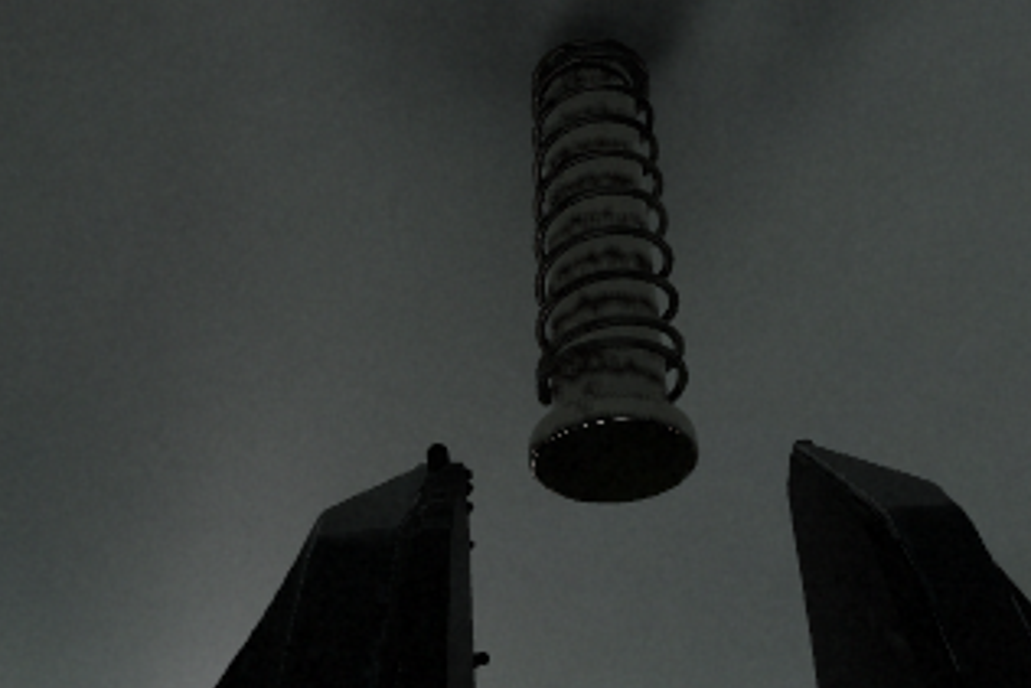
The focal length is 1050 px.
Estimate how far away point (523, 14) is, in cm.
12.6
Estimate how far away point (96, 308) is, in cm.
17.1
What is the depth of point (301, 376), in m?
0.191
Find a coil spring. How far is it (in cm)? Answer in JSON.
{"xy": [615, 151], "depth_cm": 11.6}
